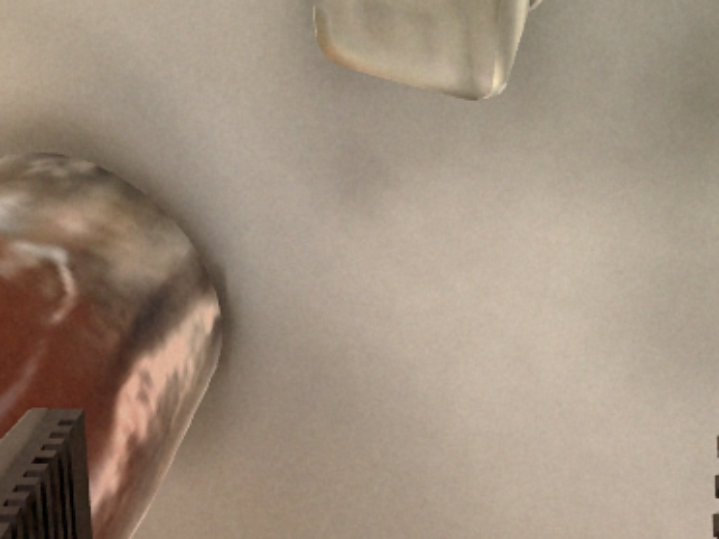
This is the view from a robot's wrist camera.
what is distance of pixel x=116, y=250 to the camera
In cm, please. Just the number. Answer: 28.0
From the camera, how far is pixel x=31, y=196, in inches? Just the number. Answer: 11.1
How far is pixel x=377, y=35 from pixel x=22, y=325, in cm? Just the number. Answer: 8.1
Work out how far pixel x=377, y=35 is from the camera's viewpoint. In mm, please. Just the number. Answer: 219
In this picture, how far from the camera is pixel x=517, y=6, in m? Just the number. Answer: 0.213
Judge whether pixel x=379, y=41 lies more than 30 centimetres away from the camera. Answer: No.
